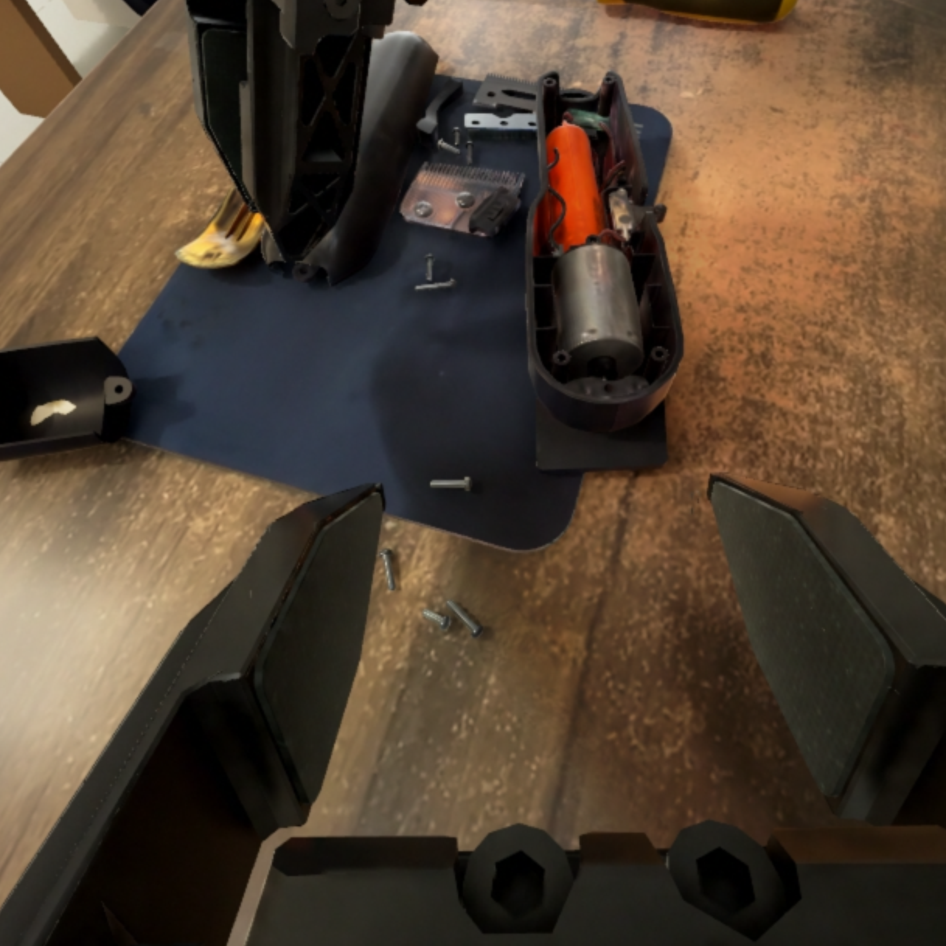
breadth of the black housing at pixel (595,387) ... 4.7 cm.
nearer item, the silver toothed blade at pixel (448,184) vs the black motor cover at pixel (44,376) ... The black motor cover.
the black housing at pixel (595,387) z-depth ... 16.7 cm.
